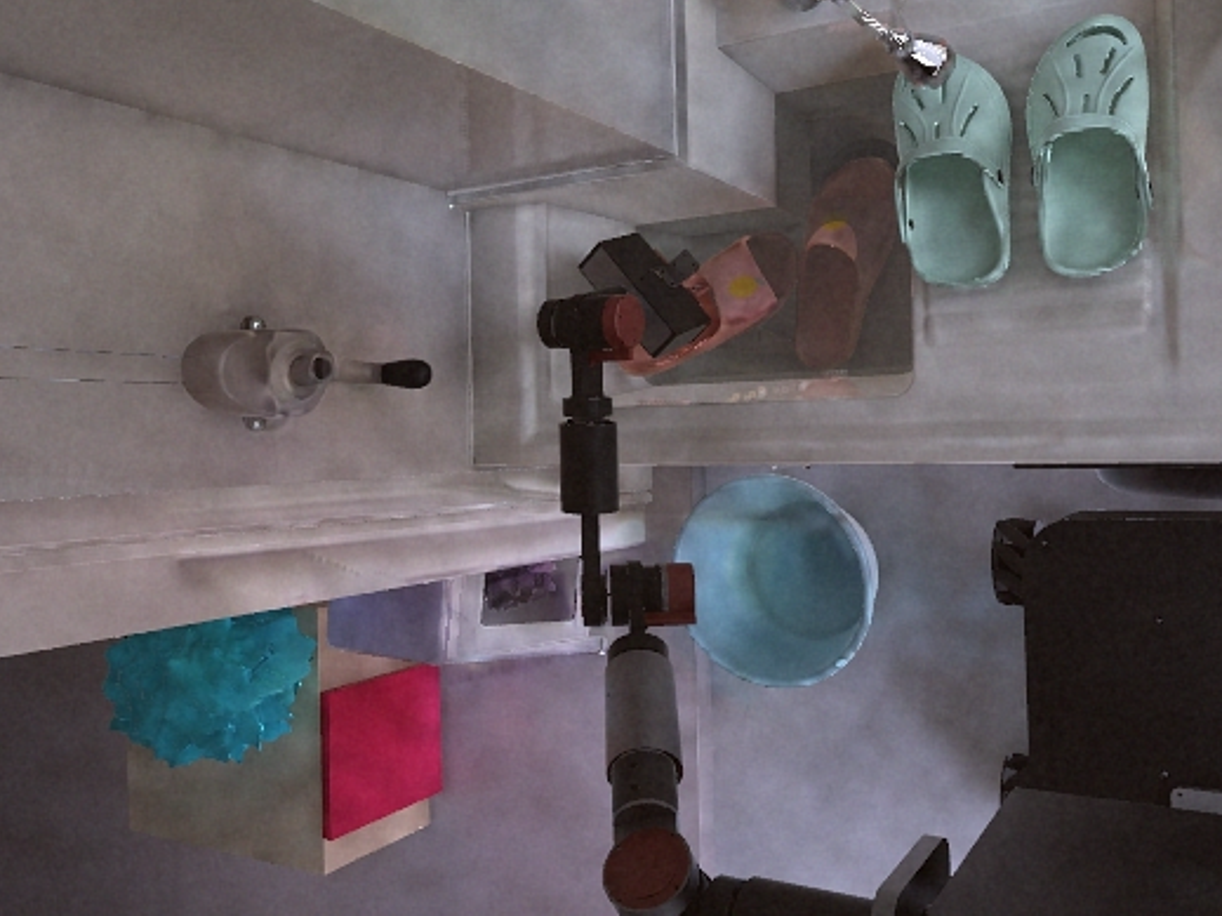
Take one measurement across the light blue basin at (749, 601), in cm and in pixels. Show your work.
Actual size ≈ 38.6 cm
Edges: (678, 533), (868, 628)
Size in pixels = √((868 - 678)² + (628 - 533)²) = 212 px
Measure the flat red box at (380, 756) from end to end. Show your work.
Actual size ≈ 30.1 cm
Edges: (379, 676), (382, 816)
Size in pixels = √((382 - 379)² + (816 - 676)²) = 140 px
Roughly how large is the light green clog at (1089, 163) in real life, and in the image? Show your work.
Actual size ≈ 23.4 cm
Edges: (1083, 19), (1095, 275)
Size in pixels = √((1095 - 1083)² + (275 - 19)²) = 256 px
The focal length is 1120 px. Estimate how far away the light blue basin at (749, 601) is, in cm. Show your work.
Depth = focal length · actual size / size in pixels = 1120 · 38.6 / 212 = 203.9 cm
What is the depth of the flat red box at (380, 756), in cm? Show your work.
Depth = focal length · actual size / size in pixels = 1120 · 30.1 / 140 = 240.8 cm
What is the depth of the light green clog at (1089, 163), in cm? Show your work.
Depth = focal length · actual size / size in pixels = 1120 · 23.4 / 256 = 102.4 cm
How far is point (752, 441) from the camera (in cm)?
120.2
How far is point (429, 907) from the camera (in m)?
2.61
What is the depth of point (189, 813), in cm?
253.4
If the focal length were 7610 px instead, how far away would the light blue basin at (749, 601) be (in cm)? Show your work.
Depth = focal length · actual size / size in pixels = 7610 · 38.6 / 212 = 1385.6 cm
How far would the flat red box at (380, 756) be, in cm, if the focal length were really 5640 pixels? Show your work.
Depth = focal length · actual size / size in pixels = 5640 · 30.1 / 140 = 1212.6 cm
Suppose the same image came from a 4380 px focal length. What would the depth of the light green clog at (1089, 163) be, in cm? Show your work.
Depth = focal length · actual size / size in pixels = 4380 · 23.4 / 256 = 400.4 cm
